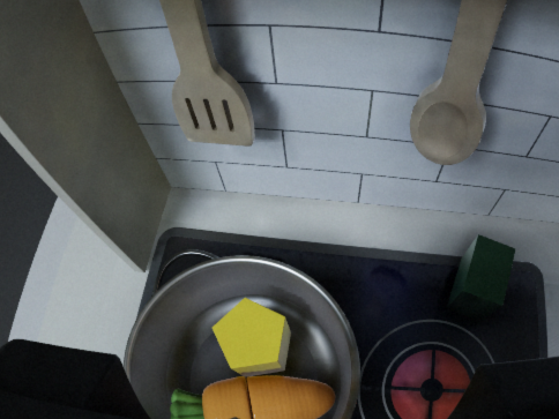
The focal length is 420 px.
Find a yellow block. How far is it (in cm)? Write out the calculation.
Position in the image: (239, 335)
Endpoints: (223, 353), (287, 323)
Size in the image = √((287 − 223)² + (353 − 323)²) = 71 px
Real size ≈ 3.8 cm
Depth = focal length × real size / size in the image = 420 × 3.8 / 71 = 22.5 cm
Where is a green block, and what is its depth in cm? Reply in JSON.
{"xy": [478, 299], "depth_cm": 22.4}
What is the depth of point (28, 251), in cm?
90.2
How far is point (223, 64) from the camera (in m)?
0.198
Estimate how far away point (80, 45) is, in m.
0.174
